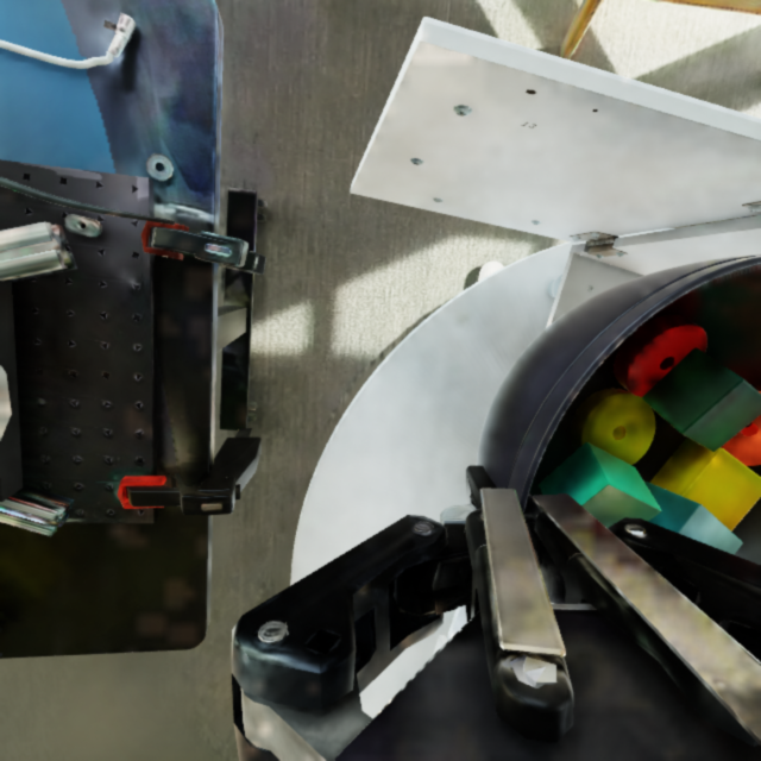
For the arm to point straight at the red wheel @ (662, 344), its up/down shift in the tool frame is 5.3 cm up.
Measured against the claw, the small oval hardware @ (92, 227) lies left.
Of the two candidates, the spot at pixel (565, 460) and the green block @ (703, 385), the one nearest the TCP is the spot at pixel (565, 460).
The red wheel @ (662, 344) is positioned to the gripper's right.
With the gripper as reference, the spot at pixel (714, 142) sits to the right.
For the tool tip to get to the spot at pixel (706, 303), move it 8.8 cm to the right, 6.8 cm up and 2.7 cm forward.
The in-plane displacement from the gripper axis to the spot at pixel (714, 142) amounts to 11.0 cm to the right and 14.0 cm up.
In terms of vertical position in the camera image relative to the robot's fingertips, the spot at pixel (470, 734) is further down.
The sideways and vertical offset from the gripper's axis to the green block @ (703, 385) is 8.6 cm to the right and 3.7 cm up.
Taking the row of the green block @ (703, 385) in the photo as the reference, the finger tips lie below it.
